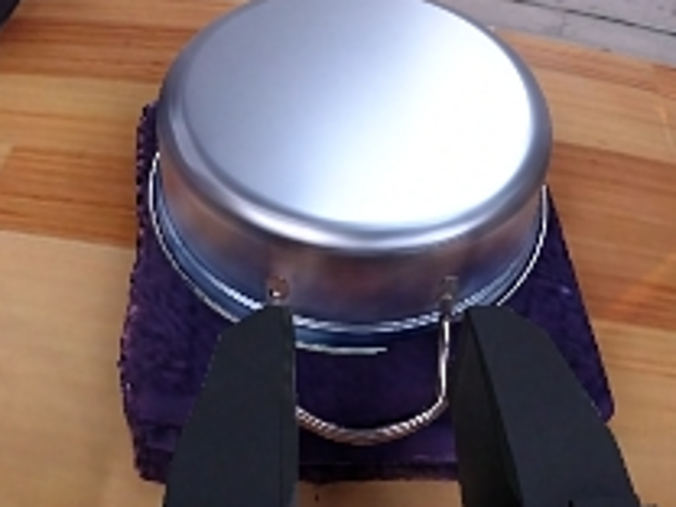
Q1. Estimate the distance between the camera and the silver pot seen at 378,105. Answer in mm. Format: JSON
A1. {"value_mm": 155}

Q2. Please determine how far apart the spot at pixel 248,82 and the silver pot seen at 378,105 are. Answer in mm. Format: JSON
A2. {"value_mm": 28}

Q3. Estimate the camera's range to the spot at pixel 40,394. Answer in mm. Format: JSON
A3. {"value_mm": 156}

